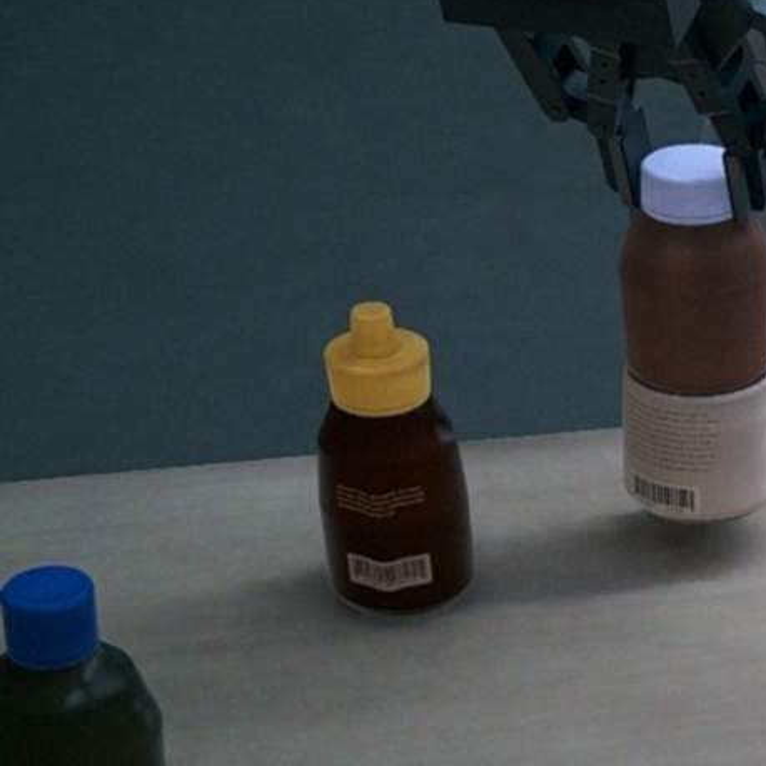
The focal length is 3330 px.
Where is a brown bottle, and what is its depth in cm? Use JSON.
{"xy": [705, 296], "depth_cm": 130.7}
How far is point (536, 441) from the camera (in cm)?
146.6
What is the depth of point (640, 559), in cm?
136.5
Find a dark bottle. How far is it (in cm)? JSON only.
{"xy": [421, 566], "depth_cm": 131.4}
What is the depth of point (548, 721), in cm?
125.2
